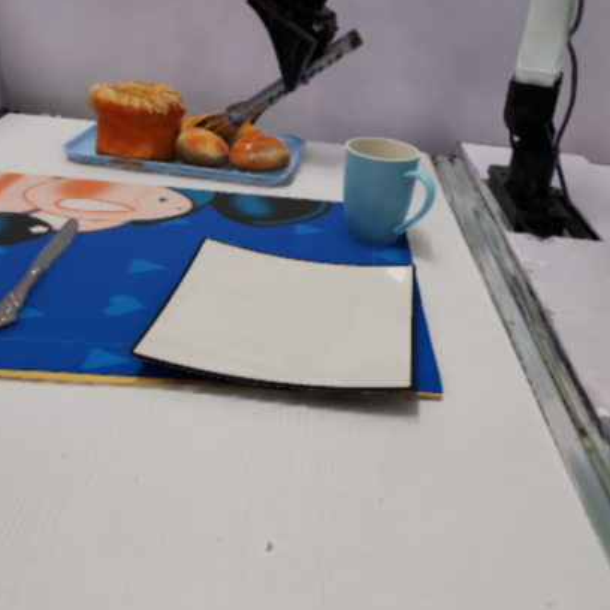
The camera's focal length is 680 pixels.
(1) How far would I have to move to get from the oval brown bread at (265, 156) to the silver table knife at (59, 241) in a straight line?
Options: 33.0 cm | 16.6 cm
Solution: 33.0 cm
(2) How much distance separates the camera from the spot at pixel (407, 42)?
Options: 70.1 cm | 43.4 cm | 113.3 cm
Solution: 113.3 cm
(3) distance the white square plate at (281, 346) and the light blue mug at (376, 186)
Options: 40.8 cm | 25.2 cm
Solution: 25.2 cm
(4) Estimate the camera's range to the silver table knife at (59, 241).
Options: 72.6 cm | 114.5 cm
Solution: 72.6 cm
(5) Would the light blue mug at (376, 186) be more than 100 cm from the camera in this shot?
Options: No | Yes
Solution: No
(6) Compute the depth of the spot at pixel (220, 280) in camera coordinates.
Options: 65.1 cm | 44.3 cm | 30.2 cm
Solution: 65.1 cm
(7) Tell me how far into the scene the white square plate at (281, 346) sits, measured from the camera.
Options: 32.0 cm | 57.1 cm | 18.0 cm
Solution: 57.1 cm
